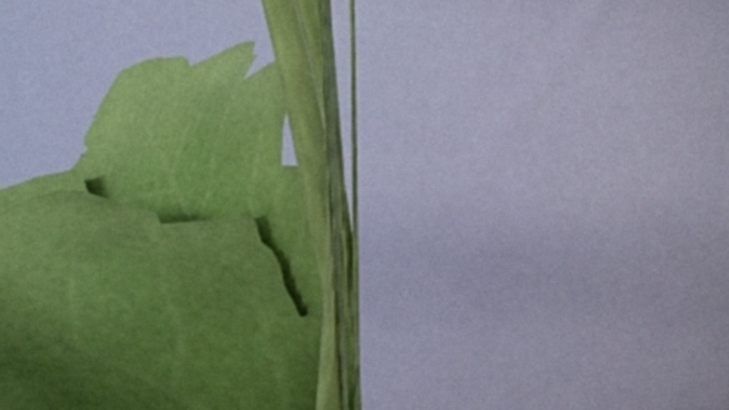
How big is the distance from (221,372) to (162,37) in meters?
0.39

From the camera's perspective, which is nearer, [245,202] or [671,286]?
[245,202]

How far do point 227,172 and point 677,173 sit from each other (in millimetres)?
407

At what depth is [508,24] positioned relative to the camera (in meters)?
0.41

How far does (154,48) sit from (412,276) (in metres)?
0.21

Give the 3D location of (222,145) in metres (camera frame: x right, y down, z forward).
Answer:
(-0.016, -0.007, 0.078)

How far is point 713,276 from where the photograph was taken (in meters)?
0.43

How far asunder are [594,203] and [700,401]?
14.9 cm

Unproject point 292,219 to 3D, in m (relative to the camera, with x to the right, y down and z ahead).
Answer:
(-0.007, 0.001, 0.067)

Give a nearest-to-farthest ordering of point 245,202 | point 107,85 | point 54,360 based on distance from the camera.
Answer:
point 54,360 < point 245,202 < point 107,85

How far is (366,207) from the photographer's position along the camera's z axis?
1.391 feet

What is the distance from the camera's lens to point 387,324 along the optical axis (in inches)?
17.08

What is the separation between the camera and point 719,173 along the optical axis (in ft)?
1.40

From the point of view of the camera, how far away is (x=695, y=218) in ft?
1.41

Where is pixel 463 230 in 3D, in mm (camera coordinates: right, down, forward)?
(61, 16, 427)

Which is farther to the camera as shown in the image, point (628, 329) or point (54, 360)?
point (628, 329)

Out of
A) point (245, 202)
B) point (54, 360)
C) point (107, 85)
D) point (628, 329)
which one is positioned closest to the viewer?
point (54, 360)

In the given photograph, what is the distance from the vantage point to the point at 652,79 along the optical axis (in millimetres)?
419

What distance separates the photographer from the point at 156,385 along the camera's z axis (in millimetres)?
51

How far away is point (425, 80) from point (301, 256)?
362 millimetres

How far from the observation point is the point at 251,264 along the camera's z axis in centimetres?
6.3

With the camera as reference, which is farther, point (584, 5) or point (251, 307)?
point (584, 5)

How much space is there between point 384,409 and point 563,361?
0.391 ft
